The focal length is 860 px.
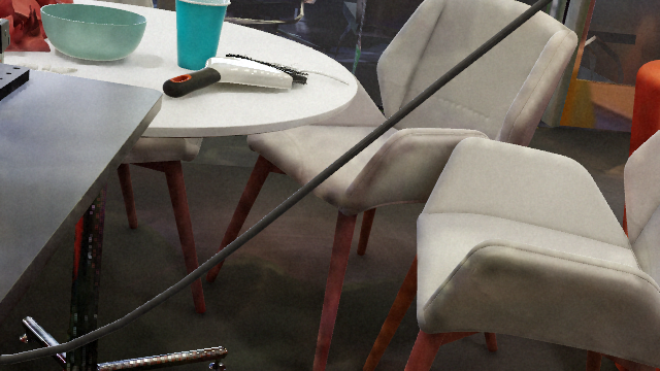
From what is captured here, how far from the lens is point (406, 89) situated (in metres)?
2.39

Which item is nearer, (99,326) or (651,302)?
(651,302)

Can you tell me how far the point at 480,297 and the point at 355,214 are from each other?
59.2 cm

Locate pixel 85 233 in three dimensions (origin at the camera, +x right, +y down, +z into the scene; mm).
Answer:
(-455, 89, 1598)

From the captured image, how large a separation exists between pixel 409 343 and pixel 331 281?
39.6 centimetres

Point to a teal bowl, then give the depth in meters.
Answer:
[106,42], 1.371 meters

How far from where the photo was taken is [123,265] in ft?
7.77

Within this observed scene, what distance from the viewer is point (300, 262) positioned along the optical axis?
255.9cm

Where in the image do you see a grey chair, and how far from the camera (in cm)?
[487,212], 180.7 cm

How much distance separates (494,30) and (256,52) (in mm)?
795

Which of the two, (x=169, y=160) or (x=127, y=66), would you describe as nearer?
(x=127, y=66)

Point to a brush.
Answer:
(241, 73)

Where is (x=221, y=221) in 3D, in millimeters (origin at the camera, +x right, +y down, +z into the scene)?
(-349, 114, 2757)

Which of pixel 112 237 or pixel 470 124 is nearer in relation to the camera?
pixel 470 124

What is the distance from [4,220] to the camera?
0.61 m

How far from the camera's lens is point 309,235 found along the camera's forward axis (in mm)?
2757

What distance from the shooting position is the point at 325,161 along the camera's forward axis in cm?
201.6

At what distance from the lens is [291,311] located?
2.27m

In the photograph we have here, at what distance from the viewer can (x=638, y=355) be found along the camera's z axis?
141.0 centimetres

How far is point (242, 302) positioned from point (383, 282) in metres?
0.46
